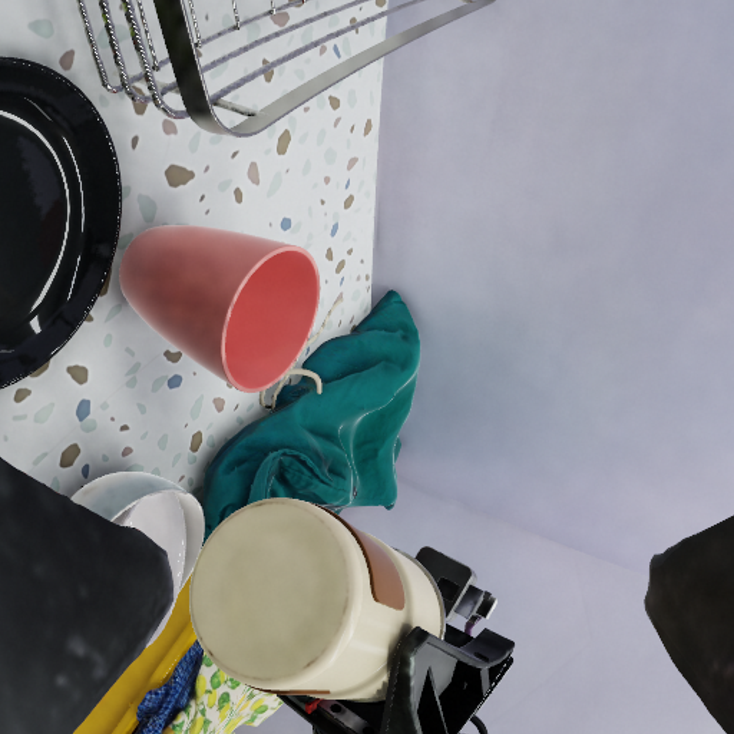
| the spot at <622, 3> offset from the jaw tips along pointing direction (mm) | 262 |
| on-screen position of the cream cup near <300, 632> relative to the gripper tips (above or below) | below |
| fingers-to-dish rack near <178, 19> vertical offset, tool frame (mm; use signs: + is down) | -128 |
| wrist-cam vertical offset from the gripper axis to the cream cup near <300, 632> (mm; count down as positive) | 52 |
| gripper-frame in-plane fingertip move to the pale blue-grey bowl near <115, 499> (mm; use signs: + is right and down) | (-166, 65) |
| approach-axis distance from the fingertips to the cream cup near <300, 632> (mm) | 37 |
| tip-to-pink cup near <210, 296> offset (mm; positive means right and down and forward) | (-90, -44, 129) |
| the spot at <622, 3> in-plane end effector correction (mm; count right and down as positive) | (179, -303) |
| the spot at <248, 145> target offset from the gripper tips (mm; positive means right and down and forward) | (-115, -151, 241) |
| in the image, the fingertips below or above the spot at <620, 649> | above |
